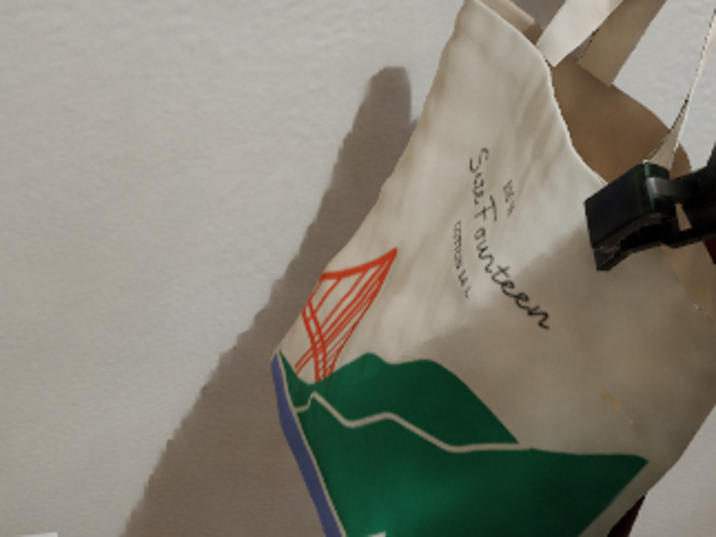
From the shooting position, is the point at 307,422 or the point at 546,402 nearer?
the point at 546,402

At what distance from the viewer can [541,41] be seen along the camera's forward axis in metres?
1.080

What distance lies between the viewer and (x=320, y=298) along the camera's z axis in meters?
1.220

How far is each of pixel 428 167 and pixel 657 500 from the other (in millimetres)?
744

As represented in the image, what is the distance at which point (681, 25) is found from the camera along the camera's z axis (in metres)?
1.340

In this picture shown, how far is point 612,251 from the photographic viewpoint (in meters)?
0.885

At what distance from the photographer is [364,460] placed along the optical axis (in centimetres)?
109.1

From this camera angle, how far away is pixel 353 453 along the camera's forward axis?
1101 mm

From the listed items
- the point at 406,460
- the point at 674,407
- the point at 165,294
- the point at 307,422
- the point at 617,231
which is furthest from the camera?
the point at 165,294

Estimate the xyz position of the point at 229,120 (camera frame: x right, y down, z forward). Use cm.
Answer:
(-9.9, -11.4, 127.2)

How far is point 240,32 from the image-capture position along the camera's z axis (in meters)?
1.223

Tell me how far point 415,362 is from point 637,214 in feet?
0.880

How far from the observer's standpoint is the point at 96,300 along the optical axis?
4.432ft

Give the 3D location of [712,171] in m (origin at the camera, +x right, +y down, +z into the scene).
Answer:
(0.178, -0.048, 0.812)

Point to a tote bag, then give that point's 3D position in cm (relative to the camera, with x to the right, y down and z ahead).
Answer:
(484,320), at (7.8, 3.2, 100.6)

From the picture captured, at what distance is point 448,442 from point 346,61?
36.4 centimetres

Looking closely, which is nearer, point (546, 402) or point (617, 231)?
point (617, 231)

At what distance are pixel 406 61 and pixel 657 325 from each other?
433mm
